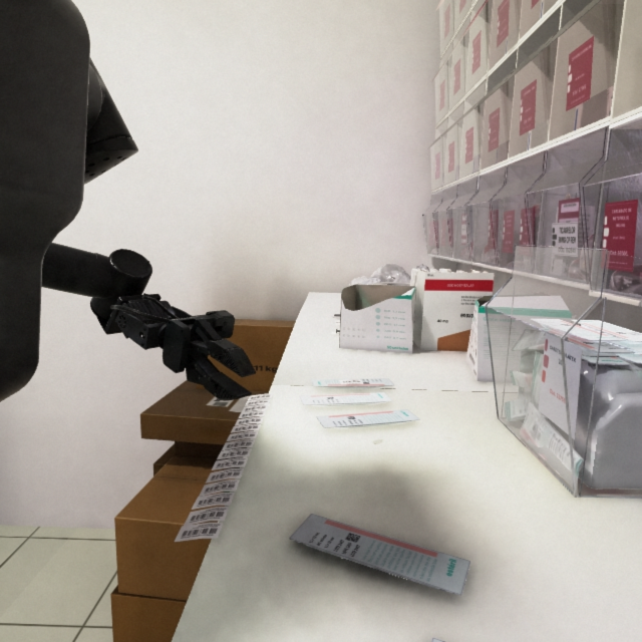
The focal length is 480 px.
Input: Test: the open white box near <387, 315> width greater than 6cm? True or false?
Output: true
